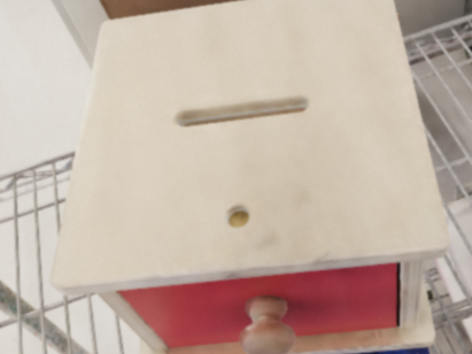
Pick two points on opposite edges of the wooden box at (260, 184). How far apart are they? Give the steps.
True size: about 14.9 cm
Edges: (63, 214), (431, 159)
Apparent size = sqrt((431 - 63)^2 + (214 - 159)^2) = 372 px
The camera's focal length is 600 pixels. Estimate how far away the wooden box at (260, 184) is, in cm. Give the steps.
Depth = focal length * true size / apparent size = 600 * 14.9 / 372 = 24.0 cm
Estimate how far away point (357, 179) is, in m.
0.233
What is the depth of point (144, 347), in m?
0.311
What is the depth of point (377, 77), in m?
0.262
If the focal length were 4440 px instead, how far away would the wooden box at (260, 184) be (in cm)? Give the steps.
Depth = focal length * true size / apparent size = 4440 * 14.9 / 372 = 177.8 cm
